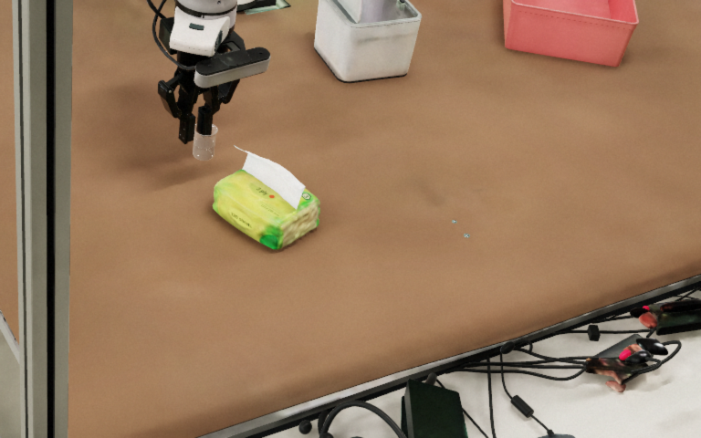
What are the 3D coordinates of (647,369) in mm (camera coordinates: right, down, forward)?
(402, 203, 1714)

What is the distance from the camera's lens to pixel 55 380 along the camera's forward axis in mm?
1343

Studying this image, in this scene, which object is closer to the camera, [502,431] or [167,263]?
[502,431]

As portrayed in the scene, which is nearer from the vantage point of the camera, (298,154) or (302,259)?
(302,259)

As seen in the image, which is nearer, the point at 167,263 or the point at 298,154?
the point at 167,263

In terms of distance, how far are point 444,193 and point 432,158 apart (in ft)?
0.32

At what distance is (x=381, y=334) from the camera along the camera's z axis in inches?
67.92

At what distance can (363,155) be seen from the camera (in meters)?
2.06

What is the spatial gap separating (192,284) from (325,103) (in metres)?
0.54

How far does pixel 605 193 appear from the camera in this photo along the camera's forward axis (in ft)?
6.80

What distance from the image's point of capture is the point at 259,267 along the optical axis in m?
1.80

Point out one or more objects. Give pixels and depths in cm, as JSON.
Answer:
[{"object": "green tissue pack", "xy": [247, 196], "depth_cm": 183.3}]

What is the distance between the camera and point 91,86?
6.921 ft

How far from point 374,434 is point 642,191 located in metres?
0.75

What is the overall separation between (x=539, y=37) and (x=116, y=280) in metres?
1.03

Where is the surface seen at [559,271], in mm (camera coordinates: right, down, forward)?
(313, 78, 1893)

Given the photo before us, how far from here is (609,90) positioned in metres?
2.35

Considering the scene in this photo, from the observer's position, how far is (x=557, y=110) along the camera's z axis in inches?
89.06
